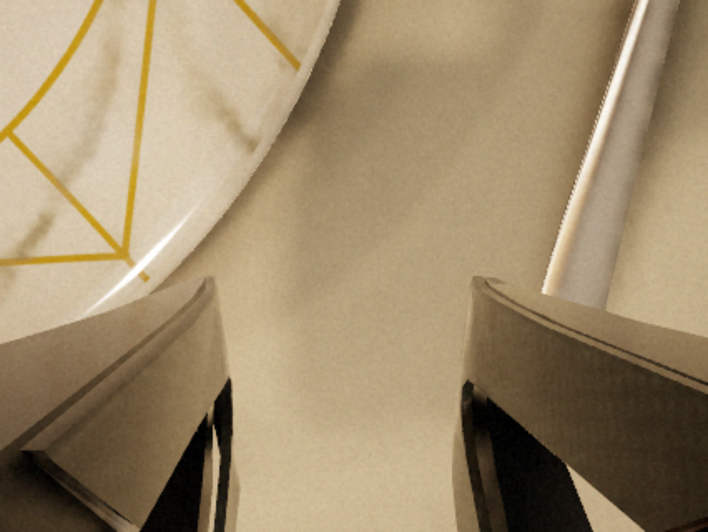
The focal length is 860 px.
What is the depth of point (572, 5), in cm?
16.8
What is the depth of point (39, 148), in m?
0.153
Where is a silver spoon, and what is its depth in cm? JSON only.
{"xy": [637, 65], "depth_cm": 16.6}
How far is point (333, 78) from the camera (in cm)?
16.9
